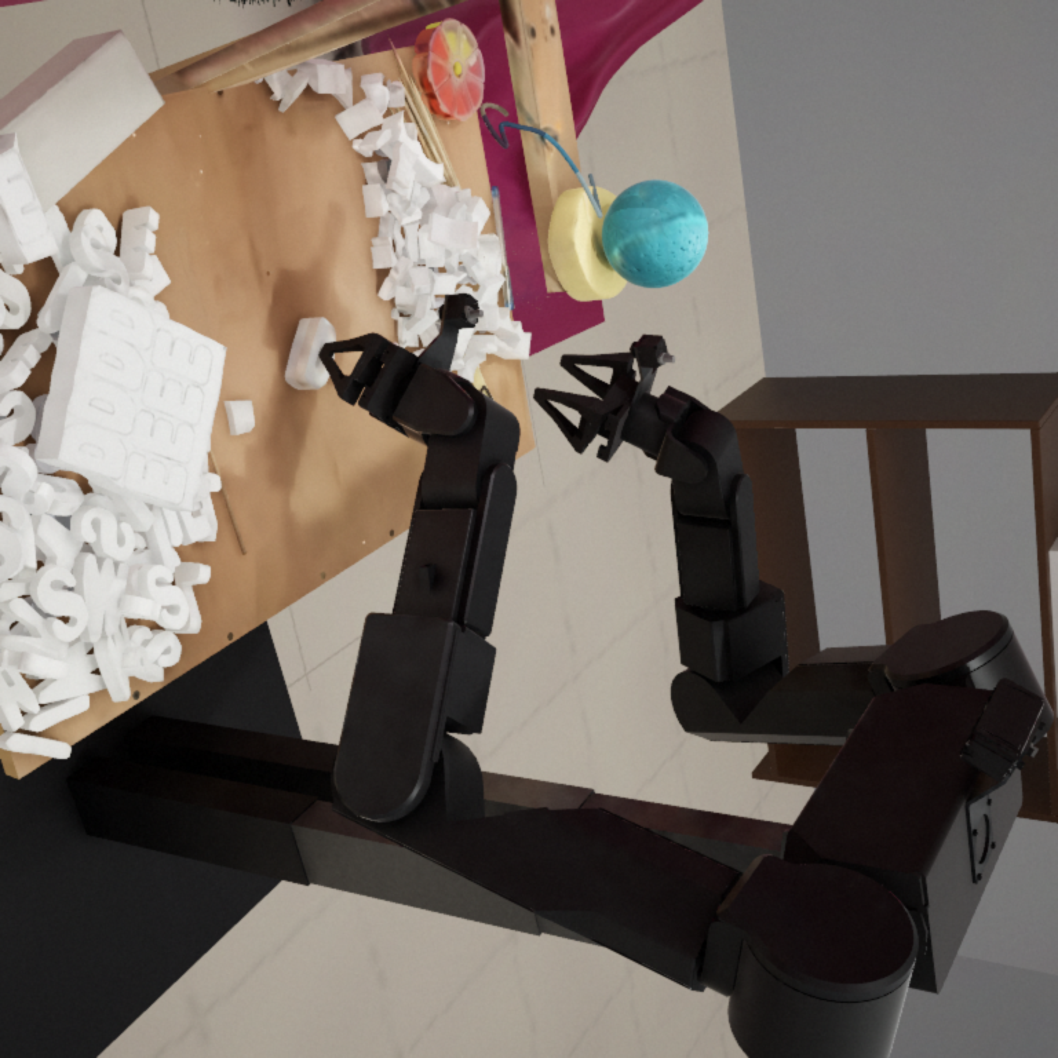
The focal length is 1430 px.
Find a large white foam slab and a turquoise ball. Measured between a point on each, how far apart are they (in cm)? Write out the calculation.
Large white foam slab: at (110, 401), depth ≈ 111.8 cm
Turquoise ball: at (670, 240), depth ≈ 111.6 cm
Difference across the image ≈ 45.3 cm
Depth difference = 111.8 - 111.6 = 0.2 cm
Total distance = sqrt(difference across the image^2 + depth difference^2) = sqrt(45.3^2 + 0.2^2) = 45.3 cm
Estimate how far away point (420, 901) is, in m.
1.444
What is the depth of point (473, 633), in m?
1.185
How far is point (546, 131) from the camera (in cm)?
113.2
